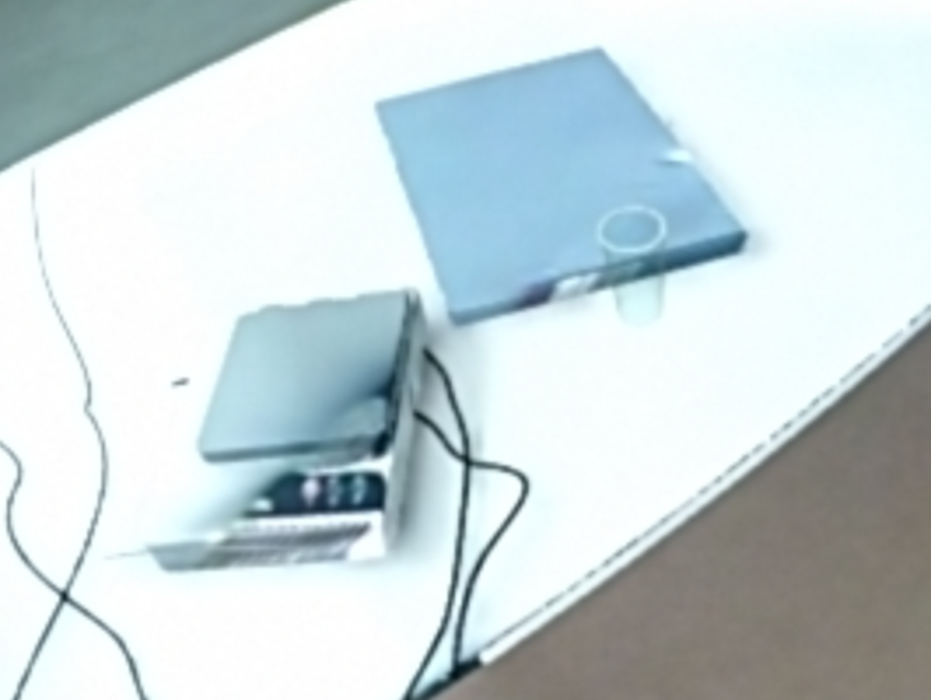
Q: Determine the distance from the scales seen at (306, 509) to the flat blue-grey slab seen at (498, 201). (in mm)
A: roughly 307 millimeters
Q: Planning a pinch grasp on the rectangular plate: how wide is it in mm?
A: roughly 122 millimeters
Q: Which is closest to the camera between the scales seen at (306, 509) and the flat blue-grey slab?
A: the scales
Q: What's the range from the camera to the rectangular plate in mm?
A: roughly 667 millimeters
